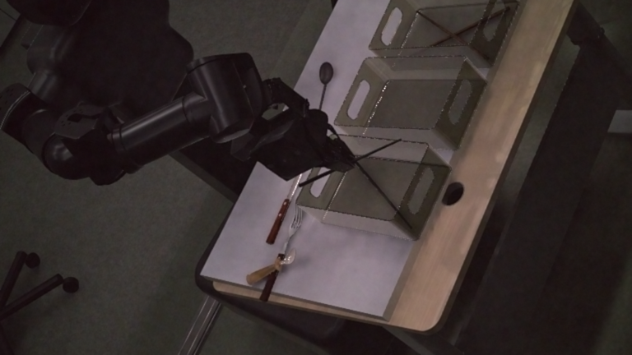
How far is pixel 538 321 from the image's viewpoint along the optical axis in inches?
98.00

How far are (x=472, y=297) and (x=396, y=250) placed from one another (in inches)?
29.16

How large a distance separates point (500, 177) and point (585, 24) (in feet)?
1.73

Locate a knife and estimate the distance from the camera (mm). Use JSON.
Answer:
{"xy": [275, 232], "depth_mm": 2194}

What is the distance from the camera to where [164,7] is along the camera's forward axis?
7.415 feet

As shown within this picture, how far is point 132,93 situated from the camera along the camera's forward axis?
2.25 meters

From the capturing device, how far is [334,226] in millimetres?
2104

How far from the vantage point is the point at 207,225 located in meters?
3.53

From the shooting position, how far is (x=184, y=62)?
2.32 m

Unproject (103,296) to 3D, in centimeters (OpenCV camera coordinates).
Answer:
(-69.4, 38.8, 371.7)

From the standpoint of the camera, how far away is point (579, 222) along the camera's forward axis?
101.07 inches

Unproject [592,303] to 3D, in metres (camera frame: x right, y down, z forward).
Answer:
(0.587, 0.268, 2.423)

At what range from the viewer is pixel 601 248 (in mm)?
2487

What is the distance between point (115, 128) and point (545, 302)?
3.665 feet

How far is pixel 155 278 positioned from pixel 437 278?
182.3 cm

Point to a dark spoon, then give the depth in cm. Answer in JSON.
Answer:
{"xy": [323, 74], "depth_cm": 237.0}

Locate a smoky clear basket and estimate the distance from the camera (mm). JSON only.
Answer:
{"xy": [350, 201], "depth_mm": 2105}

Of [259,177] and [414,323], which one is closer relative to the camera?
[414,323]

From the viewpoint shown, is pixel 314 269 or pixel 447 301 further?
pixel 314 269
